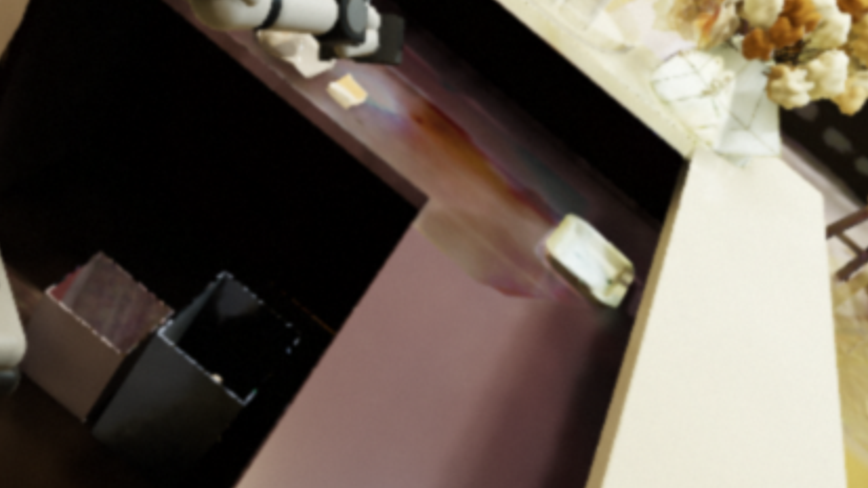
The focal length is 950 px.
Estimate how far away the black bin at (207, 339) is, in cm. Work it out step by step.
Actual size ≈ 42.2 cm
Edges: (129, 464), (256, 299)
Size in the image = sqrt((256 - 129)^2 + (464 - 299)^2) = 208 px
Depth = focal length * actual size / size in the image = 950 * 42.2 / 208 = 192.7 cm
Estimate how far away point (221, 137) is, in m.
2.36
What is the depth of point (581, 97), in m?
1.99
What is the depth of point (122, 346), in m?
2.04
